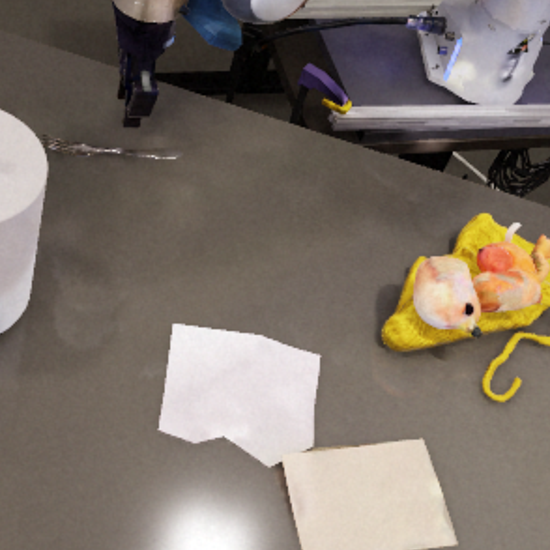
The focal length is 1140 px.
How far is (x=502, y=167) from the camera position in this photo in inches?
76.16

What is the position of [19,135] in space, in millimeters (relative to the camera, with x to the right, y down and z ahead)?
(-259, -141, 1146)

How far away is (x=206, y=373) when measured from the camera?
128.9cm

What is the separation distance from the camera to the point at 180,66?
2.968m

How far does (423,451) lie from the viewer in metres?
1.298

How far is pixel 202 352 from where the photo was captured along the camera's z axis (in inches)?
51.40

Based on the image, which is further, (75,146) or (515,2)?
(515,2)

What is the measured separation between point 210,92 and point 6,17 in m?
0.589

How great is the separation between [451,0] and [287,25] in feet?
0.865

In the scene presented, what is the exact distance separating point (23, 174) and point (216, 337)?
12.74 inches

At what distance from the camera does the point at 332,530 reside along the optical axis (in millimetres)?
1207

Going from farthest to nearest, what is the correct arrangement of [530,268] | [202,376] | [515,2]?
[515,2] > [530,268] > [202,376]

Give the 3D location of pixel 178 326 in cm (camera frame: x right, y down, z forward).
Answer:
(-11.2, 6.0, 131.9)

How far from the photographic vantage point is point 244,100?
294.8 cm

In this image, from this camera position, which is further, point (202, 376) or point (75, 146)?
point (75, 146)

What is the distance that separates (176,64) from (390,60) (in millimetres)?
1237

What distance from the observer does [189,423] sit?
1244 millimetres

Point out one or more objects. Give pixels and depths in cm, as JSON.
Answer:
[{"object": "beige rectangular sheet", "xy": [333, 524], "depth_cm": 121.1}]
